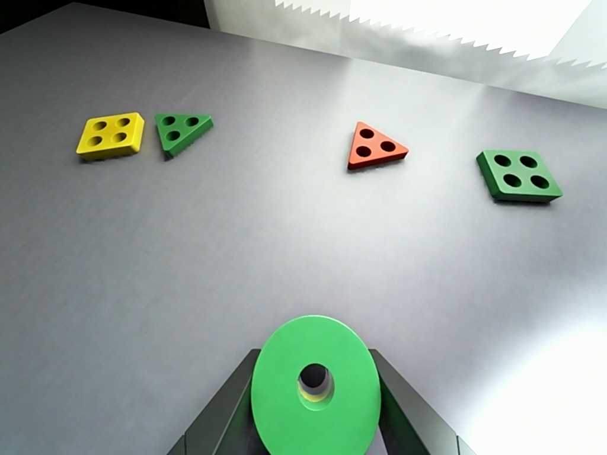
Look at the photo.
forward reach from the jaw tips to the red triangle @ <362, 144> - 11 cm
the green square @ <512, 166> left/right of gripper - Right
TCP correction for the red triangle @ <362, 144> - Right 5 cm; up 10 cm
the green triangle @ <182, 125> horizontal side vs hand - Left
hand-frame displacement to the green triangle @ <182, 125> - Left 11 cm; up 12 cm; forward 13 cm
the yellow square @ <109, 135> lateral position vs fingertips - Left 17 cm
